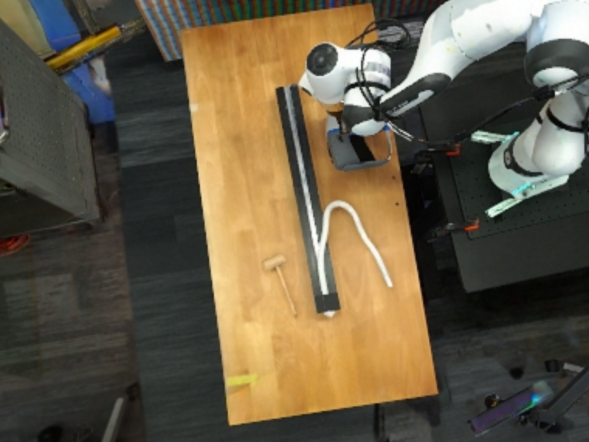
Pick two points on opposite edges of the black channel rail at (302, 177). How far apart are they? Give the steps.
True span ≈ 68.4 cm
Endpoints: (285, 86), (329, 316)
Span in the image = √((329 - 285)² + (316 - 86)²) = 234 px
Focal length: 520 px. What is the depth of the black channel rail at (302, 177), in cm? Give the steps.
Depth = focal length · true span / span in the image = 520 · 68.4 / 234 = 152.0 cm
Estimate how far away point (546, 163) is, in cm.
110.5
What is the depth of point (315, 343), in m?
1.49
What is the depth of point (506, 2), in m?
0.81
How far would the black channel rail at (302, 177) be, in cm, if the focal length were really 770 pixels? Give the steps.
Depth = focal length · true span / span in the image = 770 · 68.4 / 234 = 225.1 cm
